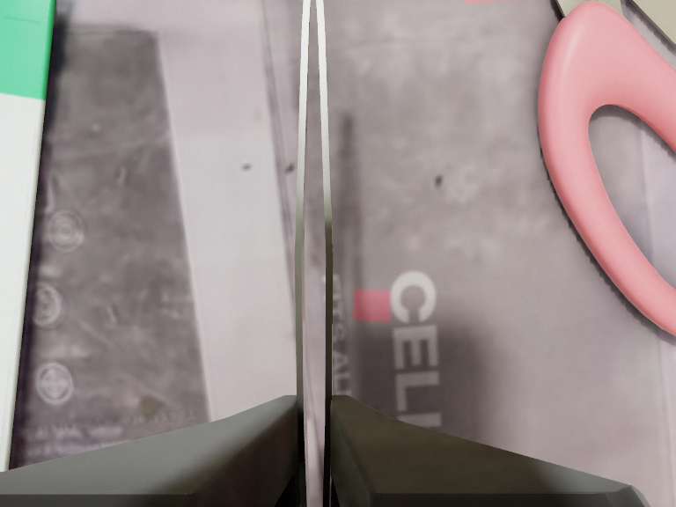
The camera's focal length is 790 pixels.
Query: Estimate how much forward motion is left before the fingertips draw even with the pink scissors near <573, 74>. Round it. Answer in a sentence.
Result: Projected onto the approach axis, the distance from the fingertips to the pink scissors near <573, 74> comes to 0.05 meters.
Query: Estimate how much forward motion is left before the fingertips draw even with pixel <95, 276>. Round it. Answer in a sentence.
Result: Projected onto the approach axis, the distance from the fingertips to pixel <95, 276> comes to 0.05 meters.
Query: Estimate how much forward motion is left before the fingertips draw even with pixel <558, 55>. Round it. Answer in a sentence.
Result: Projected onto the approach axis, the distance from the fingertips to pixel <558, 55> comes to 0.05 meters.
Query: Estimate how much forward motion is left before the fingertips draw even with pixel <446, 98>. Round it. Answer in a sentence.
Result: Projected onto the approach axis, the distance from the fingertips to pixel <446, 98> comes to 0.06 meters.
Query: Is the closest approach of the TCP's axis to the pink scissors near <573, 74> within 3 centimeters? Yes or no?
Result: no
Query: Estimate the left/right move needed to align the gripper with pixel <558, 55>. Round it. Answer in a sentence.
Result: With respect to the gripper tips, the lateral displacement of pixel <558, 55> is 0.05 meters to the right.
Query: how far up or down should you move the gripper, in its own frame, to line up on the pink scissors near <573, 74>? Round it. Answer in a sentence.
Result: For the arm to point straight at the pink scissors near <573, 74>, its up/down shift in the tool frame is 0.05 meters up.
